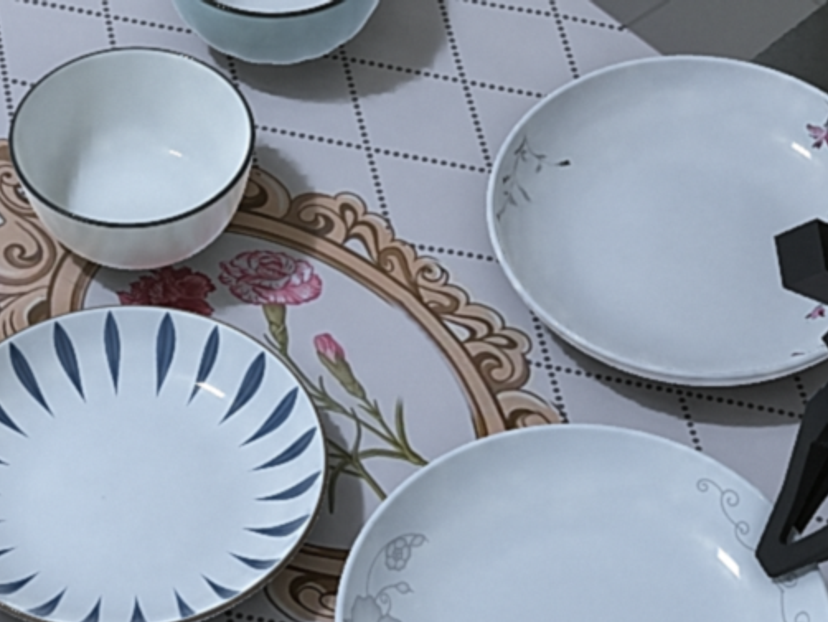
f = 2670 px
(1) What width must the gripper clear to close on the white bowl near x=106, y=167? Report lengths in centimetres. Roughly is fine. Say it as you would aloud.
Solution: Eleven centimetres
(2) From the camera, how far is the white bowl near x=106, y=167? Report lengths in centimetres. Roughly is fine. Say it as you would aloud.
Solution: One hundred thirty-two centimetres
